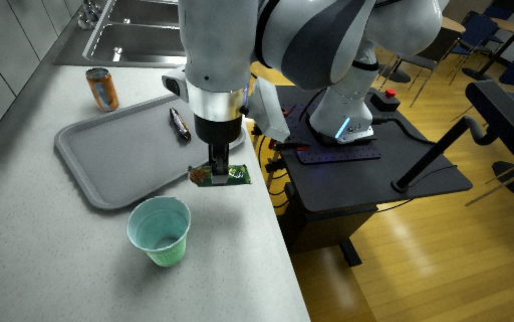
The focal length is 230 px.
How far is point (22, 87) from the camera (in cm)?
67.0
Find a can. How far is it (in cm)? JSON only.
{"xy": [104, 79], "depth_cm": 60.7}
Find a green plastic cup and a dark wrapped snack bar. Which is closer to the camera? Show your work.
Green plastic cup: pixel (159, 225), depth ≈ 42.3 cm
Dark wrapped snack bar: pixel (181, 132), depth ≈ 62.2 cm
Comparison: 42.3 < 62.2
Answer: green plastic cup
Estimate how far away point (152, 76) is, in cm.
82.3
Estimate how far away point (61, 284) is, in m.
0.38
